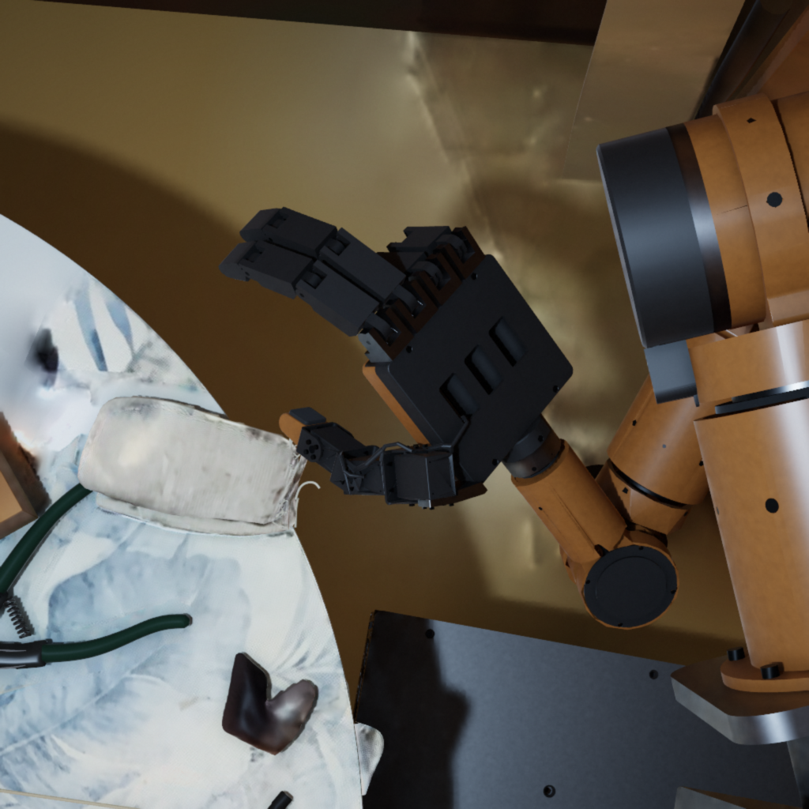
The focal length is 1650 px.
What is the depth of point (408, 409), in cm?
116.3
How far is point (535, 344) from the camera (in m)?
1.21
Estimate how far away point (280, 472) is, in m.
1.33
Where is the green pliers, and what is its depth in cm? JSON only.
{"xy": [65, 652], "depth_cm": 131.3}
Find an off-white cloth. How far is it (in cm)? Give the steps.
Location: (136, 464)
Edge pixels: (87, 437), (297, 505)
Apparent span = sqrt((297 - 87)^2 + (505 - 437)^2) = 221 px
True span: about 17.9 cm
Depth = focal length * true span / apparent span = 1650 * 17.9 / 221 = 133.6 cm
